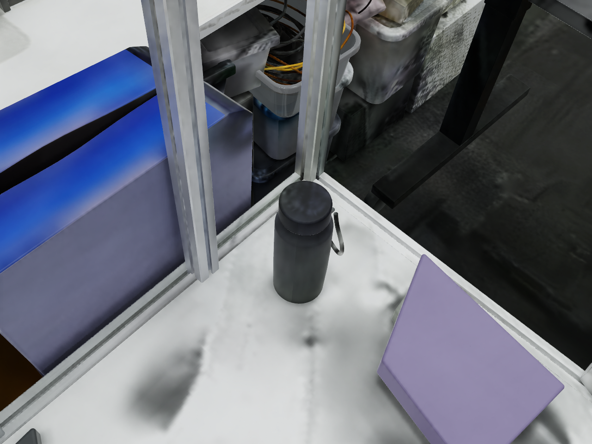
Tell which is farther away: the lilac box at pixel 433,328 or pixel 493,96.
pixel 493,96
From the camera's point of view, how much farther is pixel 382,190 than pixel 498,388? Round it.
0.73 metres
the depth at the dark grey flask at pixel 309,255? Round it.
0.86 metres
How far away from the viewer does pixel 451,131 sit? Round it.
1.66 metres
pixel 544,373 vs pixel 533,162, which is further away
pixel 533,162
